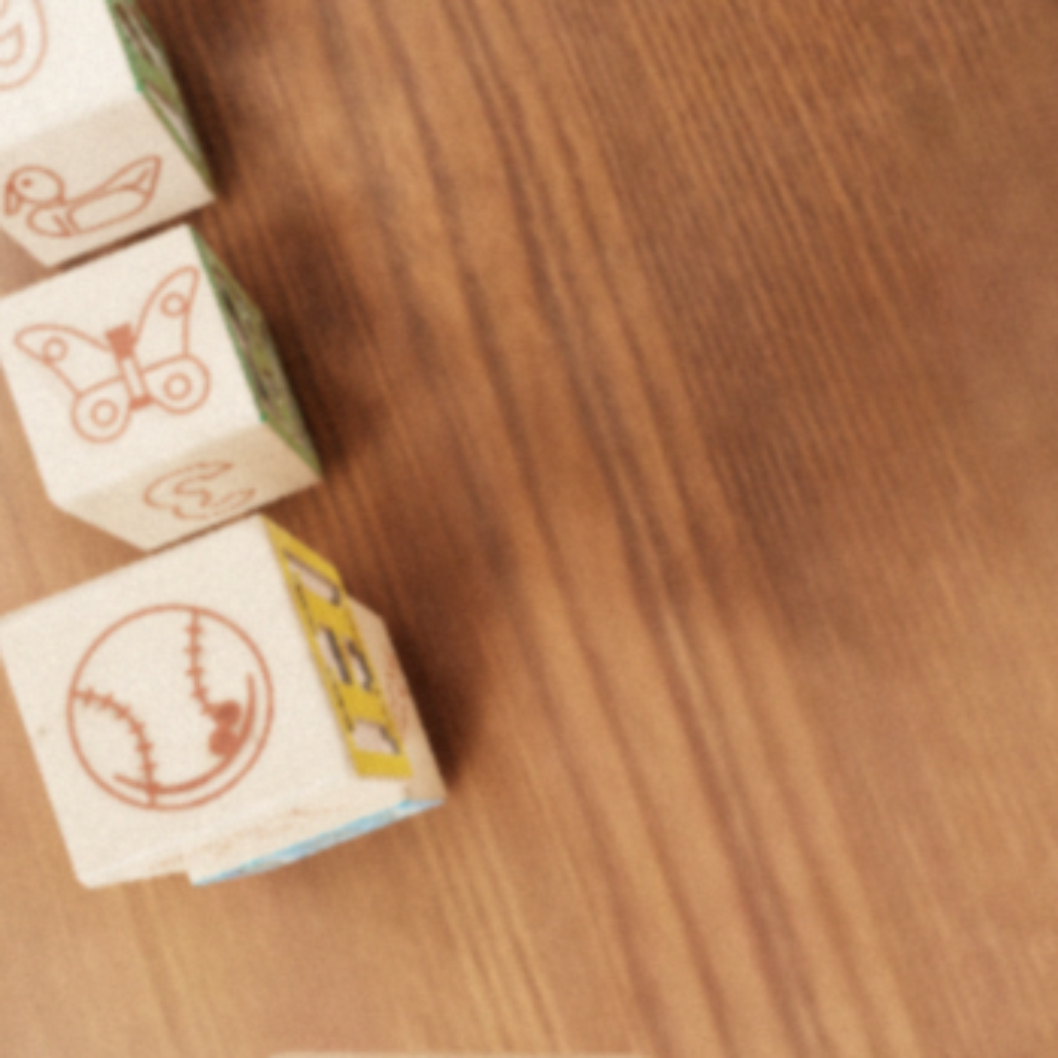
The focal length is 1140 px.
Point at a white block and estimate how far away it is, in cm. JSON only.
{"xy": [150, 674], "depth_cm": 11.4}
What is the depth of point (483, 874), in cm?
17.1
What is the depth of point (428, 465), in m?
0.18
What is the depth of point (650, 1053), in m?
0.17
